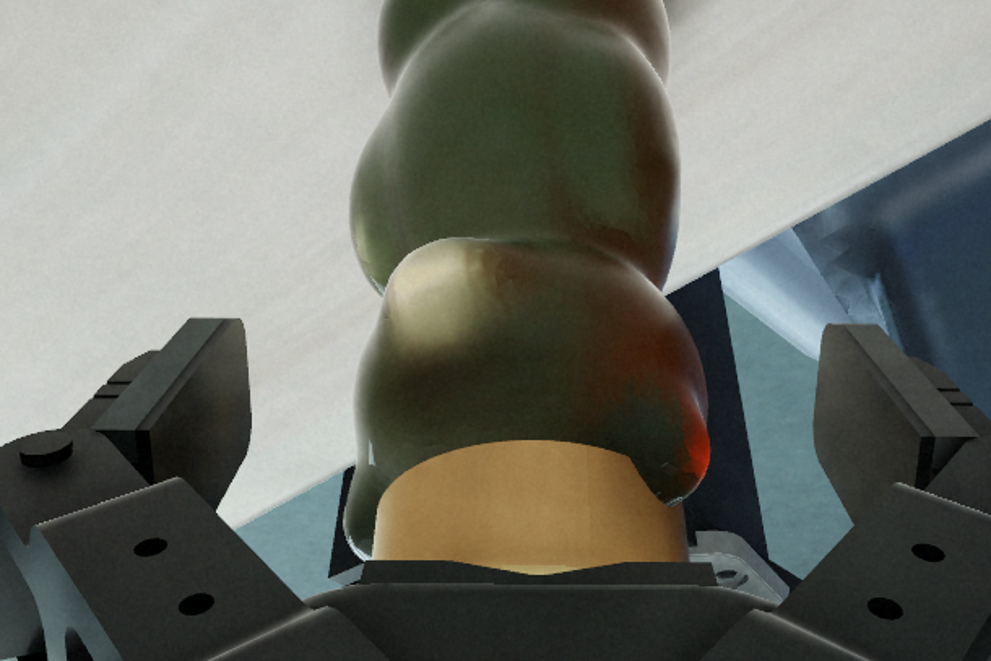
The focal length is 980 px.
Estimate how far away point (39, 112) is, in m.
0.237
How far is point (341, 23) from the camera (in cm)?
21.8
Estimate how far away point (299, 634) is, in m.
0.065
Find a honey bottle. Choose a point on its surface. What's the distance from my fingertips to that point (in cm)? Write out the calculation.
Where the fingertips would meet: at (533, 363), depth ≈ 15.3 cm
Honey bottle: at (523, 247), depth ≈ 13.4 cm
Forward = object depth − fingertip depth = 13.4 − 15.3 = -1.9 cm
Right of the fingertips ≈ -0.1 cm
Down from the fingertips ≈ -1.9 cm
Total distance = √(forward² + right² + down²) = √((-1.9)² + (-0.1)² + (-1.9)²) = 2.7 cm
